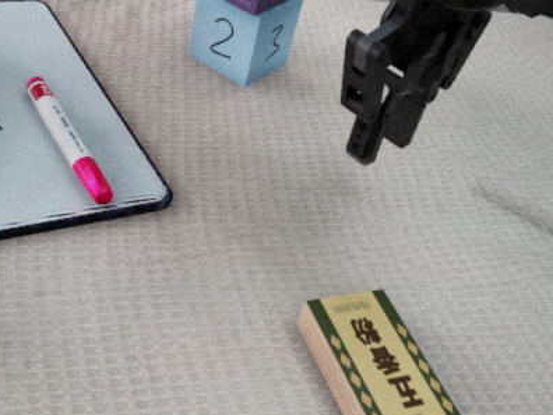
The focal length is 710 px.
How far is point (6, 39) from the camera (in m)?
0.615
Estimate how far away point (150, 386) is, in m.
0.407
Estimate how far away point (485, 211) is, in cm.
59.7
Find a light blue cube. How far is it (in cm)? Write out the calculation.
Pixel: (222, 41)
Edges: (189, 44), (291, 44)
Apparent size = 291 - 189 = 102 px
Physical size ≈ 9.7 cm
Distance from the camera = focal length × physical size / apparent size = 710 × 9.7 / 102 = 67.5 cm
